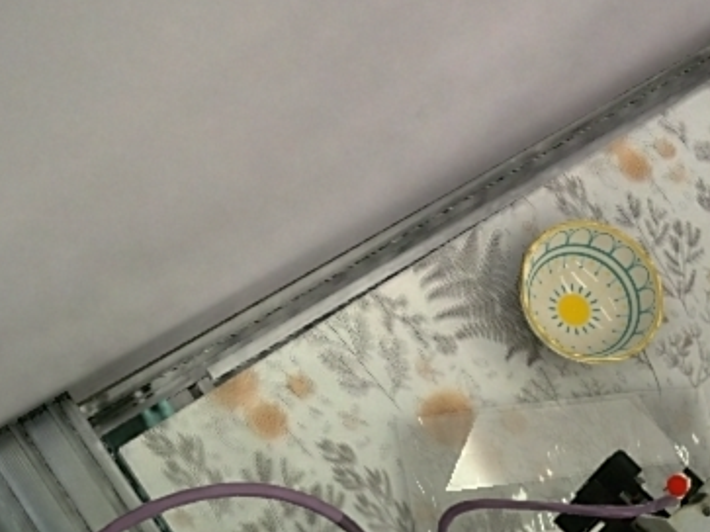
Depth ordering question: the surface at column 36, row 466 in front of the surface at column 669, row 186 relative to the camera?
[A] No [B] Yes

B

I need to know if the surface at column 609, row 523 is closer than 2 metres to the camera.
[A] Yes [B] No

A

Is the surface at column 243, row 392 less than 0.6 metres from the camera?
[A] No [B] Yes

A

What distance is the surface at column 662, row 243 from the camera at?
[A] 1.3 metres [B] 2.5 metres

A

